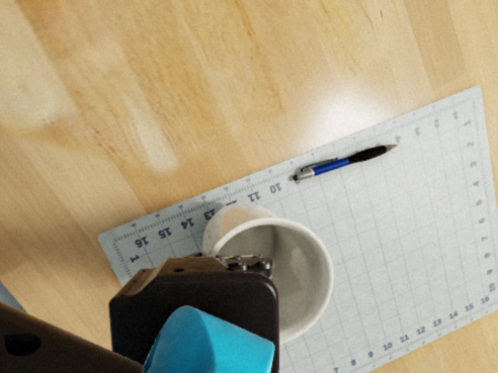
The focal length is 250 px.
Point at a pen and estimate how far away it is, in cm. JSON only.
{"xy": [314, 172], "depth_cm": 26.2}
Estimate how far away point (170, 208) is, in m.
0.255
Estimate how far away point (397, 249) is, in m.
0.304
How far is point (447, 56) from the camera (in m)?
0.276
